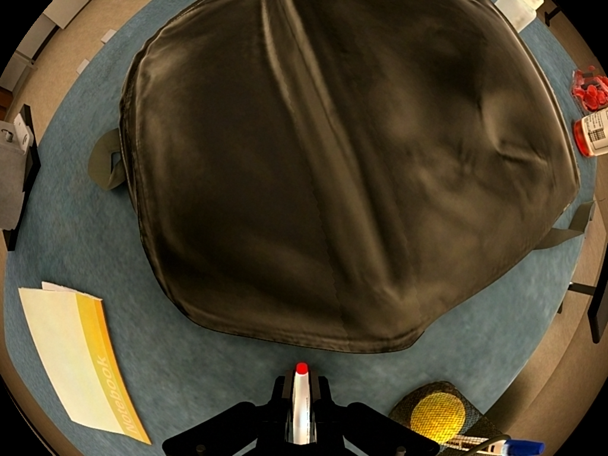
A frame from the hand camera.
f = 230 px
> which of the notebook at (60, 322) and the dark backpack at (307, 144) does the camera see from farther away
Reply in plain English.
Seen from the camera, of the notebook at (60, 322) and the dark backpack at (307, 144) the further one is the notebook.
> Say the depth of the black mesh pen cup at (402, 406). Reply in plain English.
Measured from the camera, the black mesh pen cup at (402, 406) is 16.1 centimeters away.
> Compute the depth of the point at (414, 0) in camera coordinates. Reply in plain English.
The camera sees the point at (414, 0) at a depth of 8.6 centimeters.
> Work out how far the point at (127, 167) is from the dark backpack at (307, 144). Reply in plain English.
A straight line from the point at (127, 167) to the dark backpack at (307, 144) would be 13.8 centimeters long.
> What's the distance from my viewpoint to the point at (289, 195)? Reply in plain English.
The point at (289, 195) has a depth from the camera of 12.6 centimeters.
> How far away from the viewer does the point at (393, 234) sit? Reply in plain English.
Relative to the camera, the point at (393, 234) sits at a depth of 10.5 centimeters.
